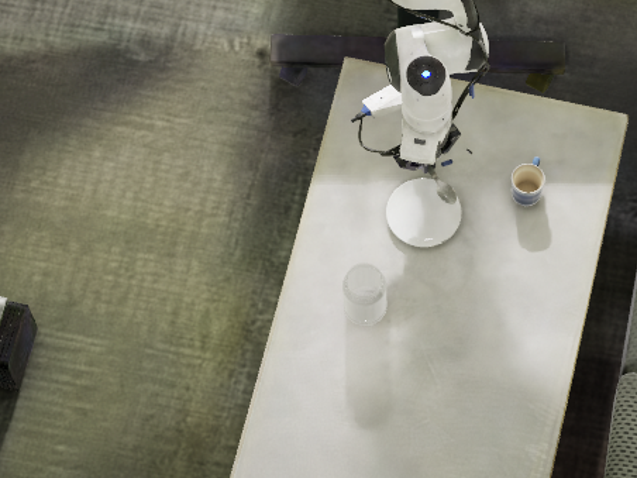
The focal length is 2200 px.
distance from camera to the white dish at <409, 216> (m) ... 4.11
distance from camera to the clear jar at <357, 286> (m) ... 4.05
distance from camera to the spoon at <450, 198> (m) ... 4.07
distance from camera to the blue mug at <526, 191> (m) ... 4.12
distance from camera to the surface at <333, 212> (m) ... 4.13
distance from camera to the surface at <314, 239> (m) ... 4.11
